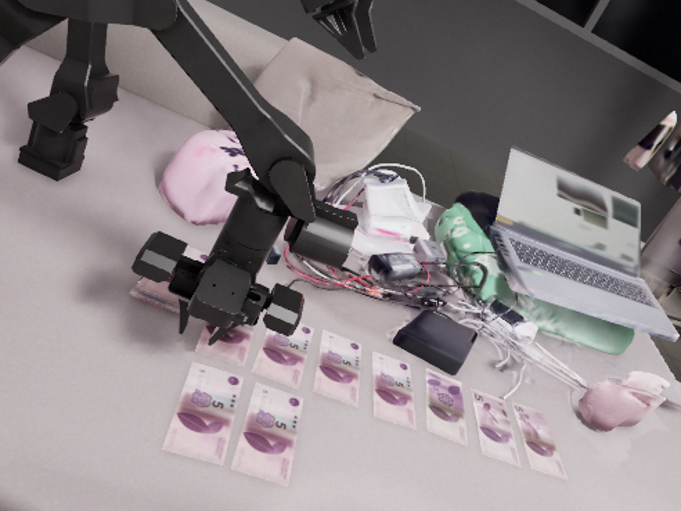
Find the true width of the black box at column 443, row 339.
Roughly 10.7cm
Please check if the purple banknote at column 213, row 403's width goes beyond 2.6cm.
Yes
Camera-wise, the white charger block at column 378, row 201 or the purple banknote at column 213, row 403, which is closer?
The purple banknote
